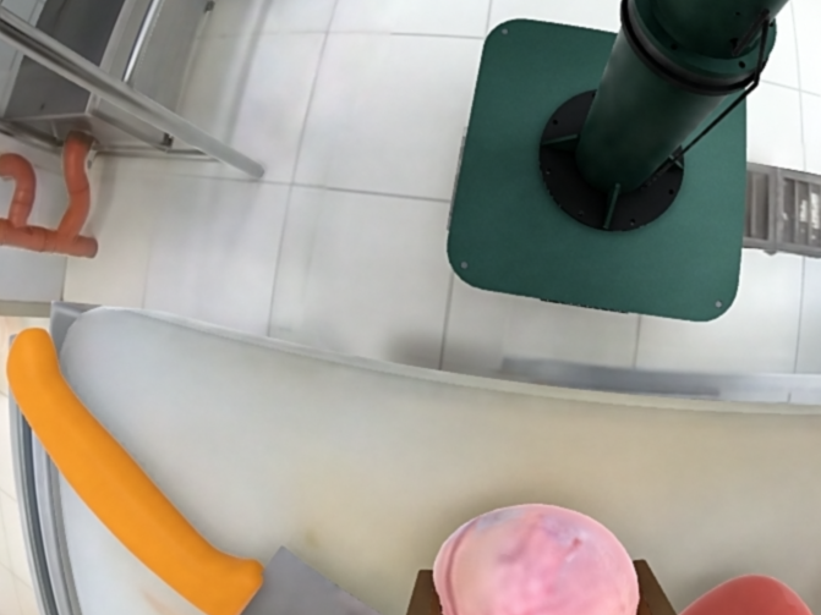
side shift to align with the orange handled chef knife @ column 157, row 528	Left: 12.4 centimetres.
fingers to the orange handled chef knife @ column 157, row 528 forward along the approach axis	0.9 centimetres.
